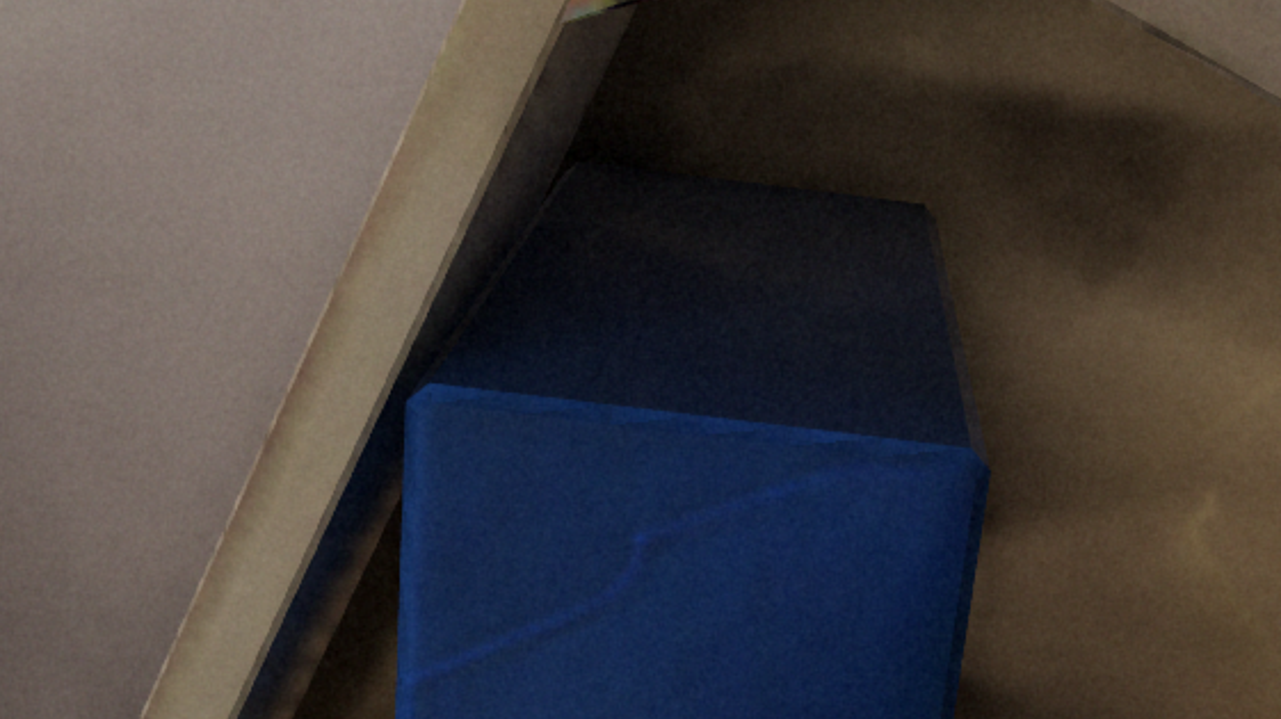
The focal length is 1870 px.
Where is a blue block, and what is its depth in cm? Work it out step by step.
Location: (729, 505)
Edges: (402, 514), (974, 580)
Size in pixels = √((974 − 402)² + (580 − 514)²) = 576 px
True size ≈ 2.9 cm
Depth = focal length × true size ÷ size in pixels = 1870 × 2.9 ÷ 576 = 9.4 cm
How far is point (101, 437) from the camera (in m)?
0.159
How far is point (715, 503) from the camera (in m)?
0.093
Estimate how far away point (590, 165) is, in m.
0.143
